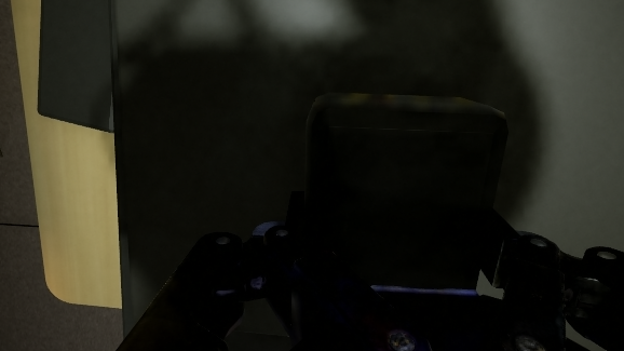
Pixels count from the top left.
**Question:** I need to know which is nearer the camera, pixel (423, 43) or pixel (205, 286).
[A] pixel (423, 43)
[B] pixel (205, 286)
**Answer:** [B]

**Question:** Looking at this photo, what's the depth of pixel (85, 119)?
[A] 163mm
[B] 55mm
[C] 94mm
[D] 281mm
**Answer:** [D]

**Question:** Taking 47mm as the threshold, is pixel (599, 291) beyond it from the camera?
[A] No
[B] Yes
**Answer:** [B]

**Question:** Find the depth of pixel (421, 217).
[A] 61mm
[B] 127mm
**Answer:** [B]

